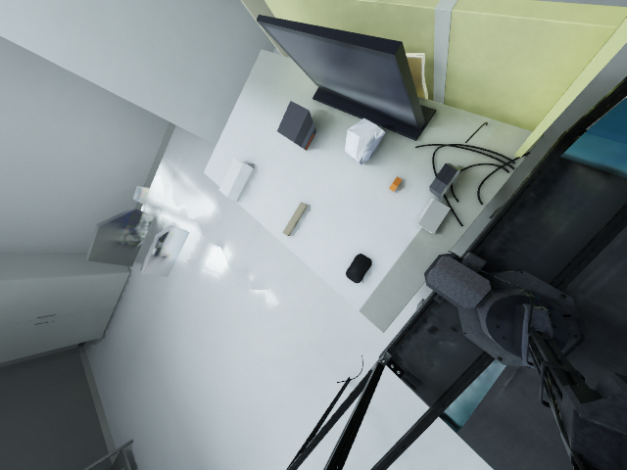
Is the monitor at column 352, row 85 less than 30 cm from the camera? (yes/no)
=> no
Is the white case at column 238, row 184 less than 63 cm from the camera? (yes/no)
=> no
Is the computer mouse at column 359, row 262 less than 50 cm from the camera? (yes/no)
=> no
